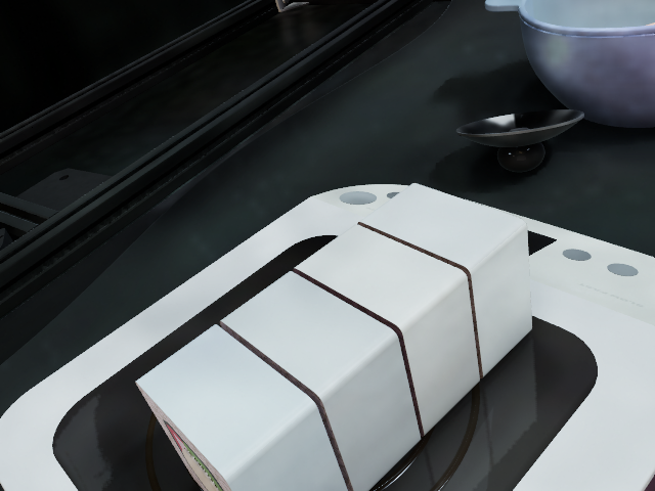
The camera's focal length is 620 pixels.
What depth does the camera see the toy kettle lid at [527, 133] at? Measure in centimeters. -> 25.8 cm
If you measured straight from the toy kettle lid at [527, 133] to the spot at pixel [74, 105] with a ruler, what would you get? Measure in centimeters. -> 35.3 cm
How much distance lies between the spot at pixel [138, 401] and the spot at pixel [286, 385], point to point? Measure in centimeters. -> 7.7 cm
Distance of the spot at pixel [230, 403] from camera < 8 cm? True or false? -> false
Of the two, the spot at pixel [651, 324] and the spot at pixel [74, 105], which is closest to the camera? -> the spot at pixel [651, 324]
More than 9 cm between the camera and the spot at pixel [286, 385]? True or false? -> true
